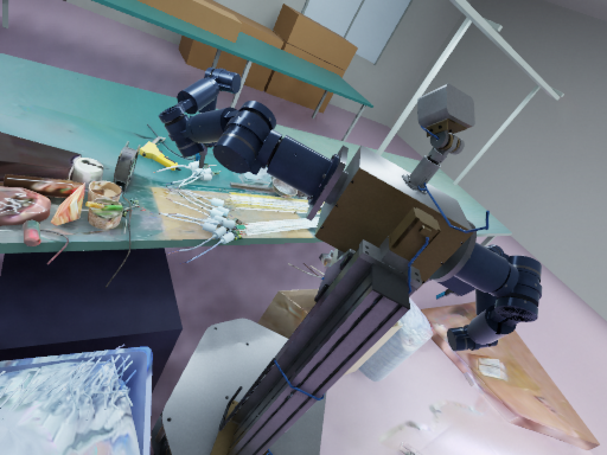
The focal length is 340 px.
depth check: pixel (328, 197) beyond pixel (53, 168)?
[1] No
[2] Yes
1
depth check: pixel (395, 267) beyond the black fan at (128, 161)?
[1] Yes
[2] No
2
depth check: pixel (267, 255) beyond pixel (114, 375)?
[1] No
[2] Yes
2
